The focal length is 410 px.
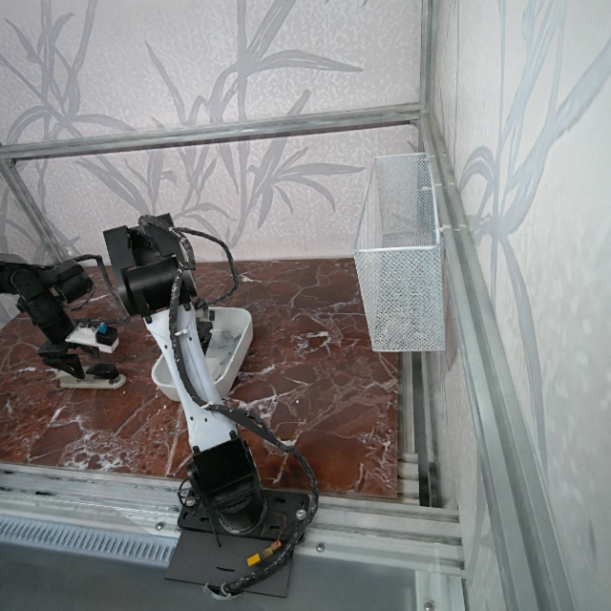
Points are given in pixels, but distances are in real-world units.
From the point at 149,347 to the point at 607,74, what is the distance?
98.8 cm

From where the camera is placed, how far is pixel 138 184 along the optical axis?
121.1 centimetres

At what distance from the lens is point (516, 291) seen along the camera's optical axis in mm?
310

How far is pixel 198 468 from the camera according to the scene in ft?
1.78

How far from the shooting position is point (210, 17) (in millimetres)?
916

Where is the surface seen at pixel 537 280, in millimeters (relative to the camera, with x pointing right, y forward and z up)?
(149, 264, 16)

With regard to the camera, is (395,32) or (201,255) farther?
(201,255)

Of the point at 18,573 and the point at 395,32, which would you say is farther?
the point at 395,32

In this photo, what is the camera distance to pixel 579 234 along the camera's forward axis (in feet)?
0.67

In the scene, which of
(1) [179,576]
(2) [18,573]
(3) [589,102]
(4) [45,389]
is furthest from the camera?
(4) [45,389]

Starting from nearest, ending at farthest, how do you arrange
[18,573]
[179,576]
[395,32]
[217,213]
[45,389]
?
1. [179,576]
2. [18,573]
3. [395,32]
4. [45,389]
5. [217,213]

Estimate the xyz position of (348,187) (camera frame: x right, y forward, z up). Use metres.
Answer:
(0.118, 1.110, 0.319)

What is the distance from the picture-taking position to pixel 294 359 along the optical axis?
2.935ft

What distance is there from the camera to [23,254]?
130.0 centimetres

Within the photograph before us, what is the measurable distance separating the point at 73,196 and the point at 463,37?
3.846 ft

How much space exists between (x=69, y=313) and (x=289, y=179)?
72.9 cm

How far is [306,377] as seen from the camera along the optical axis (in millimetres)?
848

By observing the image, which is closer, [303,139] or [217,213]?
[303,139]

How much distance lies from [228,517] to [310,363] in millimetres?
367

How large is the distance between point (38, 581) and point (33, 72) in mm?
1145

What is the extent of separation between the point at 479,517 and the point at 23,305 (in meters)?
0.82

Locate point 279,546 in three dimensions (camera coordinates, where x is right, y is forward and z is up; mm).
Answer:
(-37, 578, -340)

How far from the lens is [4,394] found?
93.8cm
